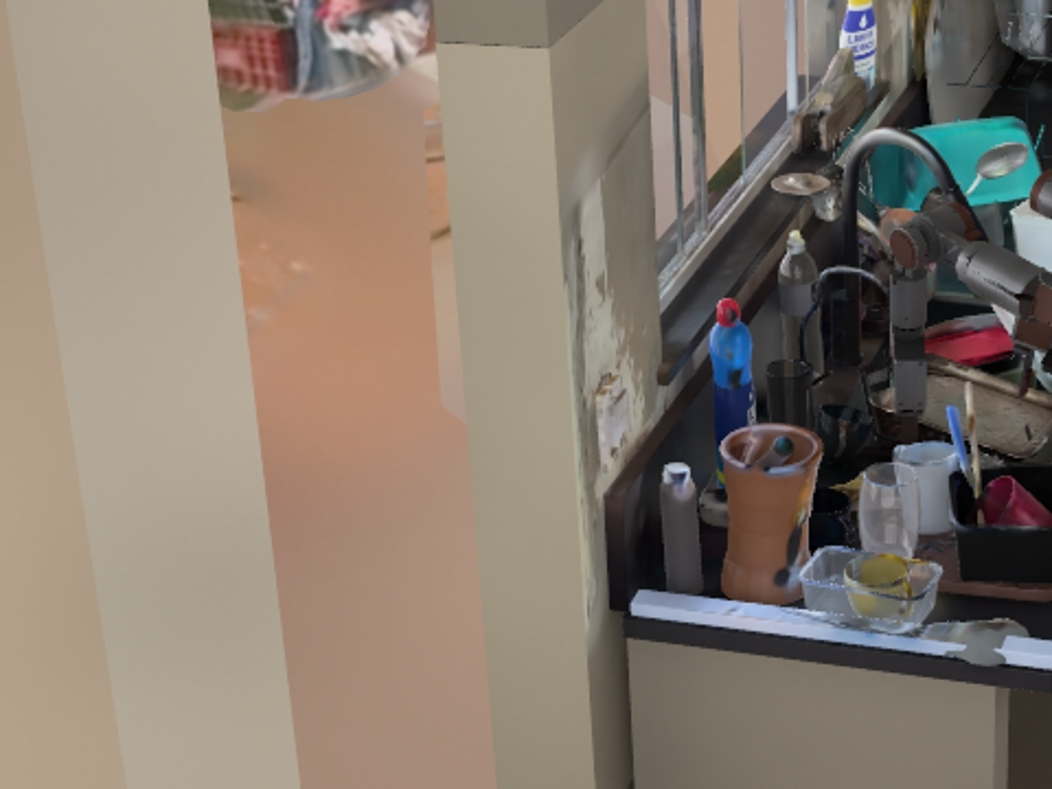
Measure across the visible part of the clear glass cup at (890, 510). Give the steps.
Actual size ~ 7.9 cm
Edges: (859, 510), (920, 510)
Size in the image = 920 - 859 = 61 px
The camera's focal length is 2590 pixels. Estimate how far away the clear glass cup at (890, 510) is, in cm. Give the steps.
Depth = focal length * actual size / size in the image = 2590 * 7.9 / 61 = 335.4 cm
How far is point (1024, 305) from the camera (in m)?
3.411
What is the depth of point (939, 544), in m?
3.487
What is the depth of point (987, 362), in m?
3.983
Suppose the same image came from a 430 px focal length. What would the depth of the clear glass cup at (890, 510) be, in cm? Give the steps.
Depth = focal length * actual size / size in the image = 430 * 7.9 / 61 = 55.7 cm
